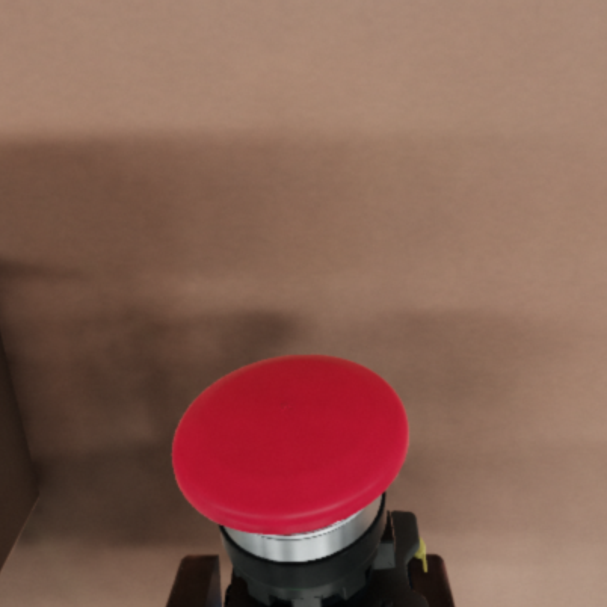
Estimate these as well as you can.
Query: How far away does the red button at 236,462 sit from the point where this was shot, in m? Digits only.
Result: 0.09
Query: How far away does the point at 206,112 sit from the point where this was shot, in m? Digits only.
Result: 0.13
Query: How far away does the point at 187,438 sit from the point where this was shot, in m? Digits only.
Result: 0.10
